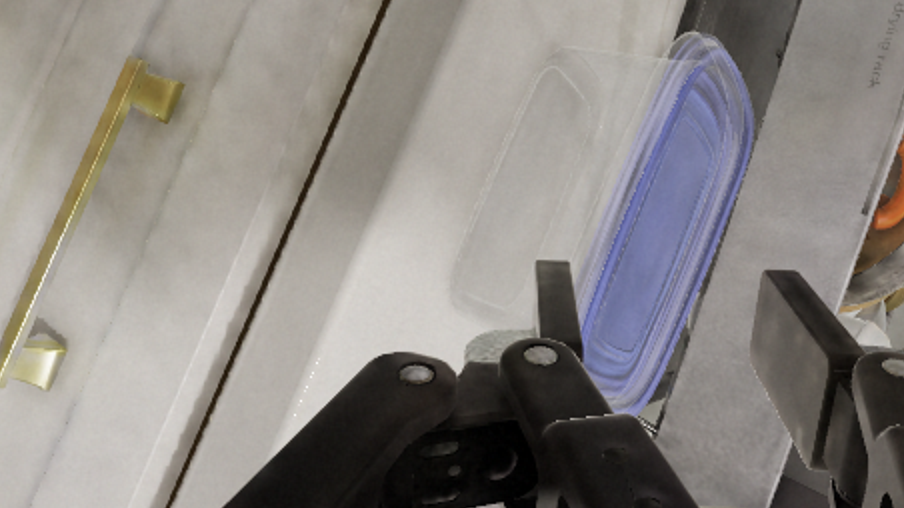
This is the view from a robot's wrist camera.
**What's the lateral misalignment of point (675,391) relative to the jaws, in mm?**
That's 58 mm right.

**how far to the clear lunchbox at (597,125) from the fingertips
(Unit: mm)**
Looks like 159 mm.

**Please report the distance between the fingertips and the purple lunchbox lid at (627,259). (Unit: mm)**
I'd put it at 153 mm.

